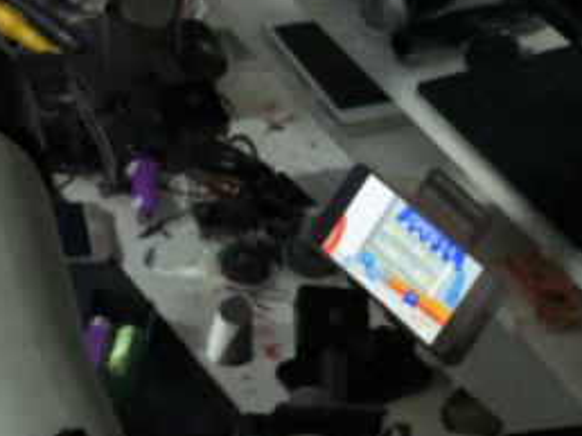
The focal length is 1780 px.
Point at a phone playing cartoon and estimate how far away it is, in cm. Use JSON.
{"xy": [375, 247], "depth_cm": 132.5}
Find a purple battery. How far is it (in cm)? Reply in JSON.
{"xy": [152, 213], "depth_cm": 147.2}
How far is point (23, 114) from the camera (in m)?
0.729
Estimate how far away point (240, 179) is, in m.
1.530
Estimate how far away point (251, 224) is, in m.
1.483
